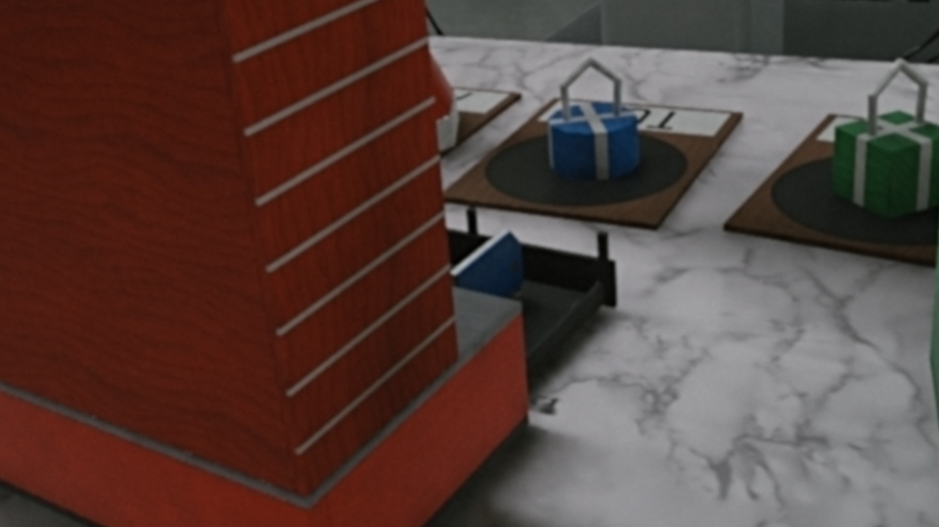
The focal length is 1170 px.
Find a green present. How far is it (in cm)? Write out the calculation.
Position in the image: (868, 152)
Edges: (886, 218), (894, 62)
Apparent span = sqrt((894 - 886)**2 + (218 - 62)**2) = 156 px
Real span ~ 6.9 cm
Depth = focal length * real span / apparent span = 1170 * 6.9 / 156 = 51.8 cm
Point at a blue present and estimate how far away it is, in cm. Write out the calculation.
Position in the image: (584, 134)
Edges: (589, 57), (595, 180)
Apparent span = sqrt((595 - 589)**2 + (180 - 57)**2) = 123 px
Real span ~ 6.3 cm
Depth = focal length * real span / apparent span = 1170 * 6.3 / 123 = 59.9 cm
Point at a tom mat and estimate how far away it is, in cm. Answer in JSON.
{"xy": [520, 159], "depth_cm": 63.9}
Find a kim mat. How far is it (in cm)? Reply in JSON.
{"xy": [904, 239], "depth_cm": 50.8}
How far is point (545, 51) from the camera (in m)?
0.833
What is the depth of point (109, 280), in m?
0.330
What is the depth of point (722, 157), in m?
0.623
